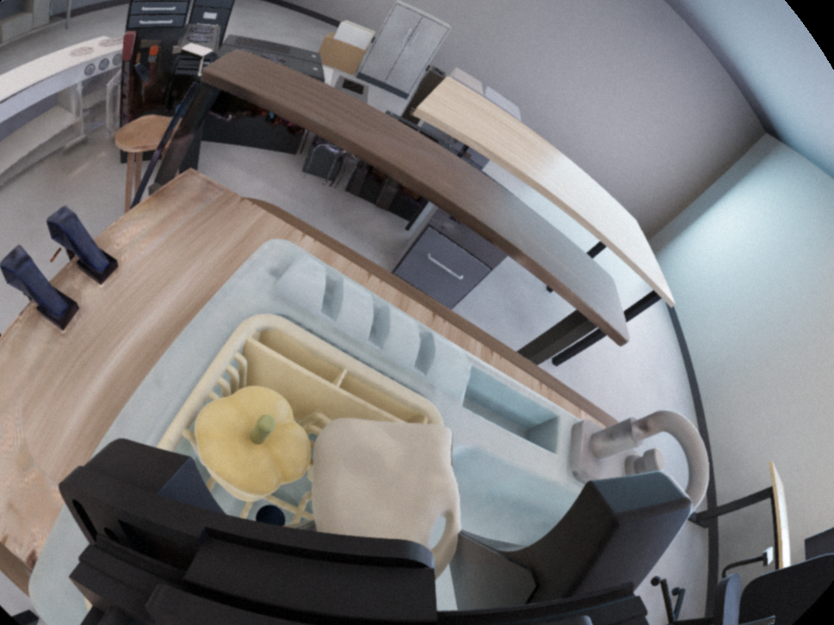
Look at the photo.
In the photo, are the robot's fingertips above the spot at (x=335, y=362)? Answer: no
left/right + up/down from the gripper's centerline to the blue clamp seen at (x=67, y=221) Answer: left 25.1 cm, then up 15.7 cm
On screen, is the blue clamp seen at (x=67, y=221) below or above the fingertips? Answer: above
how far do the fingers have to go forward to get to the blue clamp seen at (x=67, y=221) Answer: 7.9 cm
